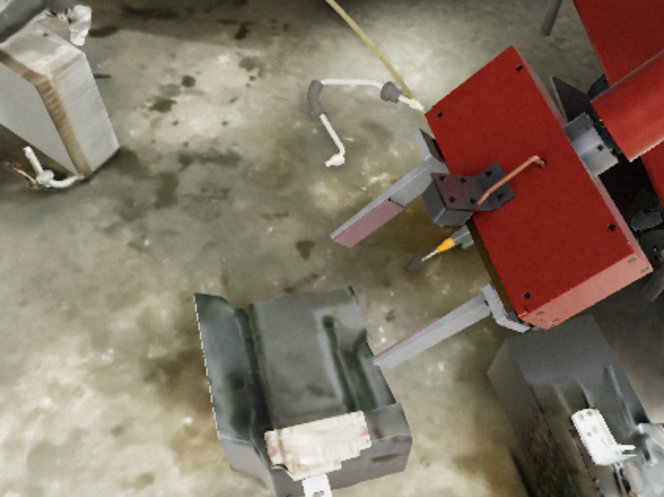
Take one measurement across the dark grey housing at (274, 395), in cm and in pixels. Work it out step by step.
True size: about 20.5 cm
Opposite edges: (212, 406), (383, 376)
Size in pixels = sqrt((383 - 212)^2 + (406 - 376)^2) = 174 px
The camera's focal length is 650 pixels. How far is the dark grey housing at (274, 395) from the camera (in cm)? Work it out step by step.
Depth = focal length * true size / size in pixels = 650 * 20.5 / 174 = 76.6 cm
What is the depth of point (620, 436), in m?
0.771
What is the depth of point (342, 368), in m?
0.789
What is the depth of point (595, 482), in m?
0.738
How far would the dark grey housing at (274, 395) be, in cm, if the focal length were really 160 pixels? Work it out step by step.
Depth = focal length * true size / size in pixels = 160 * 20.5 / 174 = 18.9 cm
